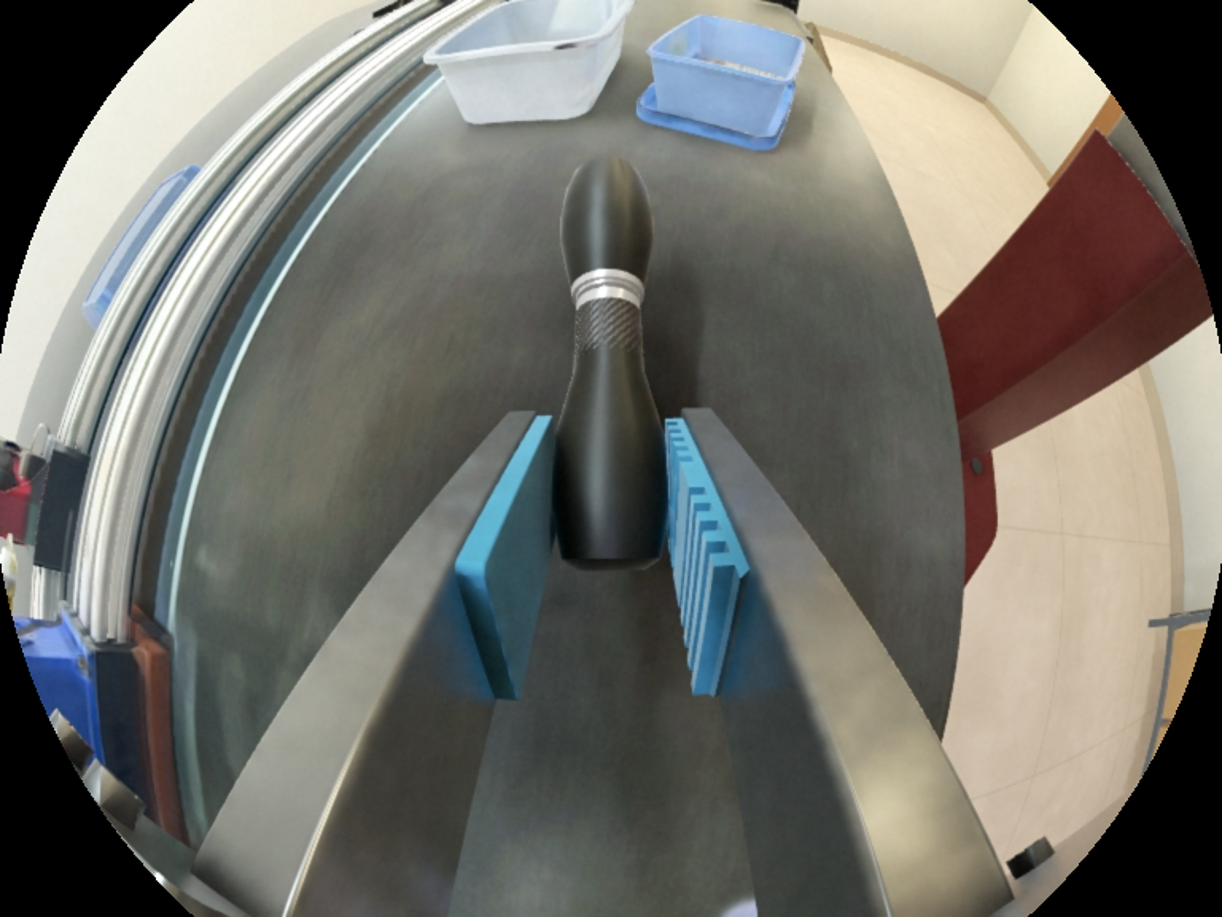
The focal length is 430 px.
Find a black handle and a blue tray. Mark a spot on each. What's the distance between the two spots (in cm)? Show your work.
Black handle: at (610, 390), depth: about 7.4 cm
Blue tray: at (707, 99), depth: about 15.3 cm
Offset in the image plane: about 17.0 cm
Depth offset = 15.3 - 7.4 = 7.9 cm
Straight-line distance = sqrt(offset in the image plane^2 + depth offset^2) = sqrt(17.0^2 + 7.9^2) = 18.7 cm
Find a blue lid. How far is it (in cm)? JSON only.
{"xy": [770, 140], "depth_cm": 15.9}
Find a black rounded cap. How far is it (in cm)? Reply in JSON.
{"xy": [608, 257], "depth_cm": 8.3}
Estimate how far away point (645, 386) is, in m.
0.079
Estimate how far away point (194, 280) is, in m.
0.110
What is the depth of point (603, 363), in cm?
7.7
